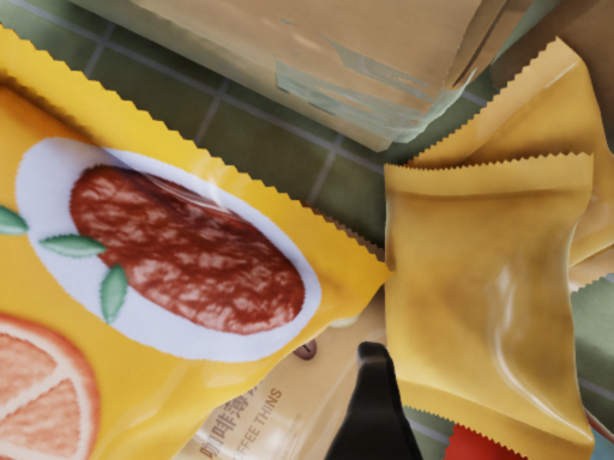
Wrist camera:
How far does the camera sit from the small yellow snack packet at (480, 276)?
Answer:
Approx. 12.1 cm
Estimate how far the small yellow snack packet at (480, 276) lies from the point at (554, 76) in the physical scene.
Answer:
Approx. 6.1 cm
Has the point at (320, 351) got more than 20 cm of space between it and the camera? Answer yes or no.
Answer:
No
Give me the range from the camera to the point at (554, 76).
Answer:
Approx. 13.4 cm
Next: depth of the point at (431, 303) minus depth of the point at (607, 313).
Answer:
Approx. -4.4 cm
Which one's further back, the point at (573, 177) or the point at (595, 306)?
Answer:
The point at (595, 306)
